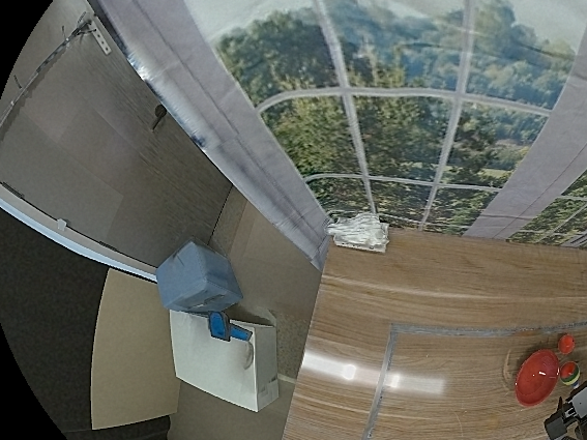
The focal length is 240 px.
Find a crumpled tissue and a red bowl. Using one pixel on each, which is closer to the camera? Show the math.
Crumpled tissue: pixel (368, 229), depth ≈ 60.5 cm
Red bowl: pixel (540, 363), depth ≈ 38.2 cm
Depths: 38.2 < 60.5
Closer to the camera: red bowl
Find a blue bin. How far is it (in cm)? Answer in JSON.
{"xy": [183, 287], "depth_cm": 114.6}
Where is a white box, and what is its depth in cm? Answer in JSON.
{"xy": [243, 373], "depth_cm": 101.6}
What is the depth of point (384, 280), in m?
0.605
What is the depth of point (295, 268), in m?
1.563
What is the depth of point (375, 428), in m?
0.428
